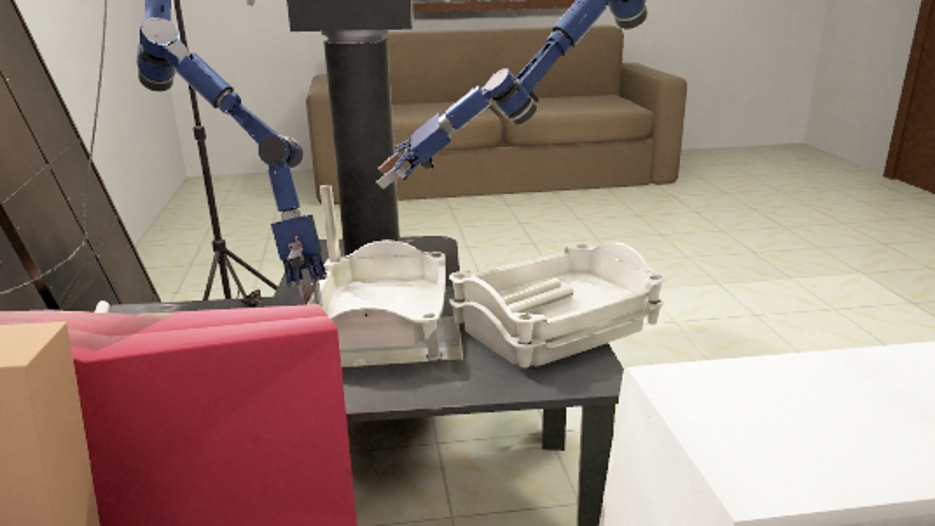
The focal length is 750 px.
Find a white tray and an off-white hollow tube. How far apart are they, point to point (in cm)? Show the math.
White tray: at (605, 282), depth: about 173.3 cm
Off-white hollow tube: at (327, 189), depth: about 170.5 cm
Offset across the image: about 66.9 cm
Depth offset = 173.3 - 170.5 = 2.8 cm
Straight-line distance = sqrt(offset across the image^2 + depth offset^2) = sqrt(66.9^2 + 2.8^2) = 67.0 cm
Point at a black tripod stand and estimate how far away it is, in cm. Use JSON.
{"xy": [221, 243], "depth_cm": 228.6}
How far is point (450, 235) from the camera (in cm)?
353.3
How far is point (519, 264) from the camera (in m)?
1.708
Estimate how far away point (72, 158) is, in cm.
230.1
